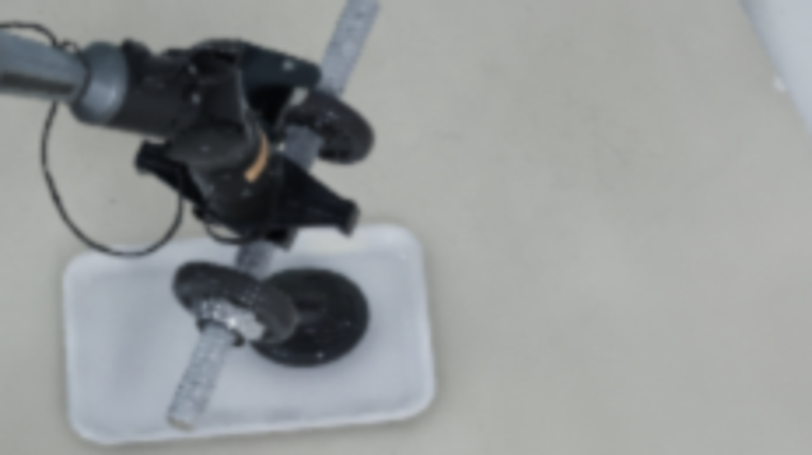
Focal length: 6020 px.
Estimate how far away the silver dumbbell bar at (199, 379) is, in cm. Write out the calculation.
True size ≈ 8.1 cm
Edges: (177, 430), (223, 327)
Size in the image = sqrt((223 - 177)^2 + (430 - 327)^2) = 113 px
Depth = focal length * true size / size in the image = 6020 * 8.1 / 113 = 431.5 cm
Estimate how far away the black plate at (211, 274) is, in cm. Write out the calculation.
True size ≈ 9.1 cm
Edges: (175, 275), (293, 325)
Size in the image = sqrt((293 - 175)^2 + (325 - 275)^2) = 128 px
Depth = focal length * true size / size in the image = 6020 * 9.1 / 128 = 428.0 cm
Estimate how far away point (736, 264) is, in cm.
440.7
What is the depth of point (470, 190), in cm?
448.6
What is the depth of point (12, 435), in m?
4.362
